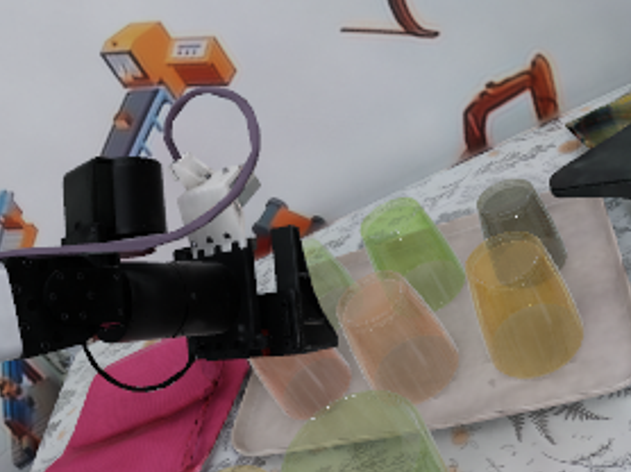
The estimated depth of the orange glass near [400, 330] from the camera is 448 millimetres.
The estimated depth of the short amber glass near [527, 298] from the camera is 402 millimetres.
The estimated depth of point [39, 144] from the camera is 767 millimetres.
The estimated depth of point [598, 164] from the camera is 233 millimetres.
